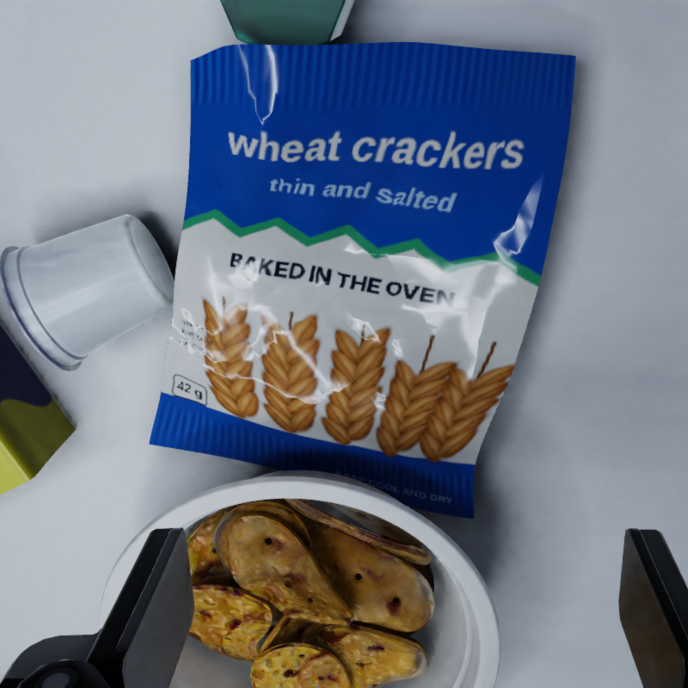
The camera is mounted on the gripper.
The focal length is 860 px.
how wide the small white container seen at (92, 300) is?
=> about 41 mm
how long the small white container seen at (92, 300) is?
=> about 59 mm
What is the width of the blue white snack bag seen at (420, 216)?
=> about 129 mm
